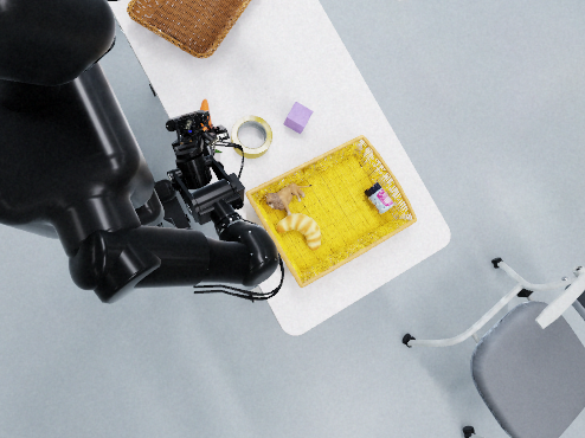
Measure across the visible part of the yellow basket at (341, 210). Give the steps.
Actual size ≈ 29.0 cm
Edge pixels: (306, 161), (360, 255)
Apparent size = √((360 − 306)² + (255 − 161)²) = 108 px
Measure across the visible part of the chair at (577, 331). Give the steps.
Actual size ≈ 60.4 cm
Edge pixels: (568, 426), (584, 267)
Apparent size = √((584 − 568)² + (426 − 267)²) = 160 px
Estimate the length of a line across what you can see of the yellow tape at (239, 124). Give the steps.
Actual size ≈ 11.6 cm
Edge pixels: (238, 119), (266, 151)
Apparent size = √((266 − 238)² + (151 − 119)²) = 43 px
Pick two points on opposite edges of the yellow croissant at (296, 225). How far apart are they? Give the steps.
Actual size ≈ 11.2 cm
Edge pixels: (284, 219), (320, 238)
Apparent size = √((320 − 284)² + (238 − 219)²) = 41 px
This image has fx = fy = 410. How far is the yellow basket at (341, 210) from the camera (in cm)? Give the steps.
Depth = focal length × actual size / apparent size = 410 × 29.0 / 108 = 110.1 cm
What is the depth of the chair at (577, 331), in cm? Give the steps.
Depth = focal length × actual size / apparent size = 410 × 60.4 / 160 = 154.8 cm
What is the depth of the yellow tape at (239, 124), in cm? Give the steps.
Depth = focal length × actual size / apparent size = 410 × 11.6 / 43 = 110.6 cm
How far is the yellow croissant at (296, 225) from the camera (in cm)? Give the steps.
Depth = focal length × actual size / apparent size = 410 × 11.2 / 41 = 112.0 cm
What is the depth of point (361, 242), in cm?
115.2
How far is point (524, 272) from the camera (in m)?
2.166
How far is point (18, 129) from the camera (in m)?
0.520
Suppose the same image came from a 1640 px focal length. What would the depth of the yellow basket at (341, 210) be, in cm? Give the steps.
Depth = focal length × actual size / apparent size = 1640 × 29.0 / 108 = 440.4 cm
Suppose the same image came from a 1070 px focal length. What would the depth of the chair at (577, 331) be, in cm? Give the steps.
Depth = focal length × actual size / apparent size = 1070 × 60.4 / 160 = 403.9 cm
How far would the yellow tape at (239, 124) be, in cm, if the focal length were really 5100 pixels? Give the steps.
Depth = focal length × actual size / apparent size = 5100 × 11.6 / 43 = 1375.8 cm
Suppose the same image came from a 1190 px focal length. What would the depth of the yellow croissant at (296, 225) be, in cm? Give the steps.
Depth = focal length × actual size / apparent size = 1190 × 11.2 / 41 = 325.1 cm
